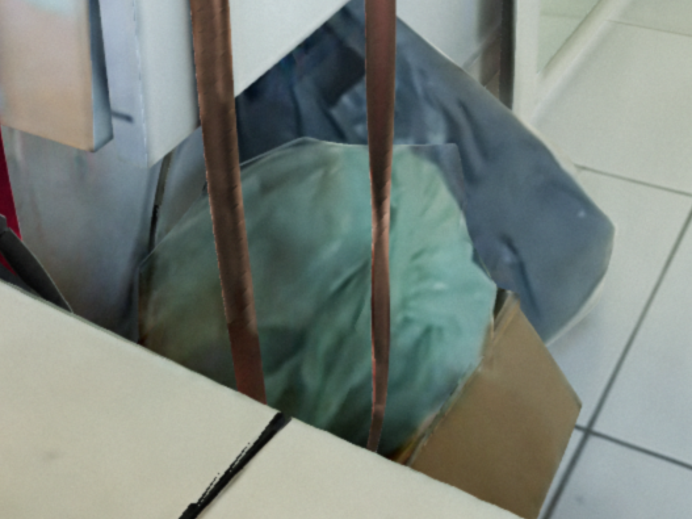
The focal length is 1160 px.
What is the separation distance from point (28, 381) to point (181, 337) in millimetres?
575

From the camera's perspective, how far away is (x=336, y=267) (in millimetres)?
839

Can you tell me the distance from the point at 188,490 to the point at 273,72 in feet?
2.810

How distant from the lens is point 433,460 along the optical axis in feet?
2.688

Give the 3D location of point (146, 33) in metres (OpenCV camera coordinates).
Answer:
(-0.067, -0.076, 0.386)

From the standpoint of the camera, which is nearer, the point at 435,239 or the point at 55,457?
the point at 55,457

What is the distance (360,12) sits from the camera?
115.9 cm

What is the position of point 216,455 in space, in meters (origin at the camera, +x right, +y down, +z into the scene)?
(-0.033, 0.049, 0.292)

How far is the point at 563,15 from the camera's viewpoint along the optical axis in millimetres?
1755

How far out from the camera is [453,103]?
46.37 inches

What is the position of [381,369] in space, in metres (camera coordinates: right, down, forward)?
(0.019, 0.061, 0.657)

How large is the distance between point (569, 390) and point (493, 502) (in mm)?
148

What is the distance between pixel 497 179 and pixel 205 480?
3.037 feet

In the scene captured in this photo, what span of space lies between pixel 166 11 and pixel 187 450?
16.9cm

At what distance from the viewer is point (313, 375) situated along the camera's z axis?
843 mm

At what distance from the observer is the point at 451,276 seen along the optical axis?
0.893 m

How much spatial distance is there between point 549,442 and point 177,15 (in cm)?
59.5

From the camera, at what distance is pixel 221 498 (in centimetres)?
28.0

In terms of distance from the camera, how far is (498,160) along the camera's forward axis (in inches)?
46.91
